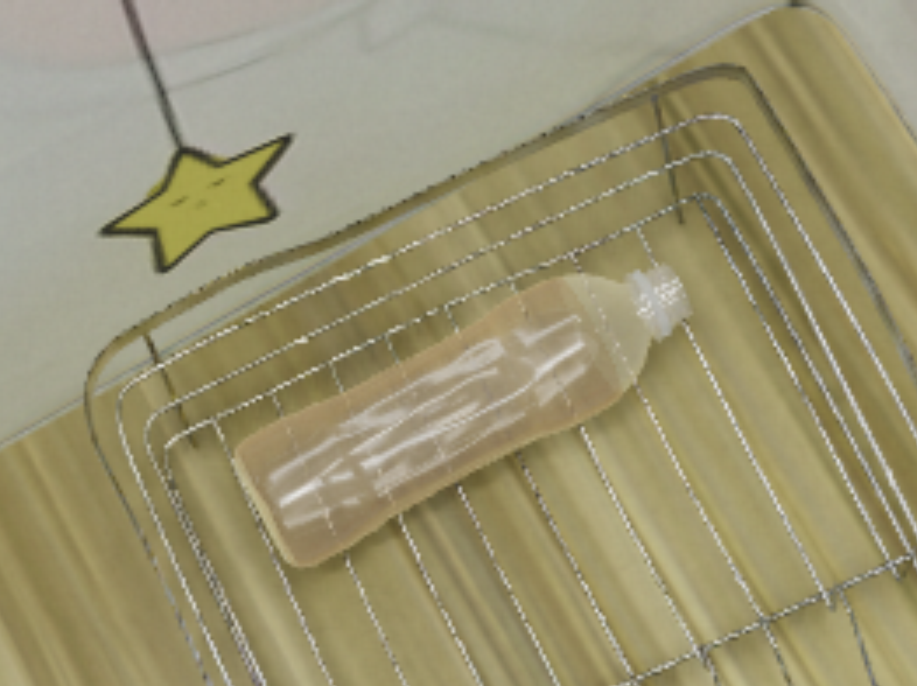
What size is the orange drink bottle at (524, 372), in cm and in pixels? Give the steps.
Physical size ≈ 20.5 cm
Edge pixels: (259, 512), (681, 290)
Apparent size = √((681 - 259)² + (512 - 290)²) = 477 px
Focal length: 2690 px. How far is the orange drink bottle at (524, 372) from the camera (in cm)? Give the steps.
Depth = focal length · physical size / apparent size = 2690 · 20.5 / 477 = 115.6 cm
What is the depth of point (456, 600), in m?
1.207
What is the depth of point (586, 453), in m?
1.221
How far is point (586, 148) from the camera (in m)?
1.263
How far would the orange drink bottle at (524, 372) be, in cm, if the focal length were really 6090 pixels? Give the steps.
Depth = focal length · physical size / apparent size = 6090 · 20.5 / 477 = 261.7 cm
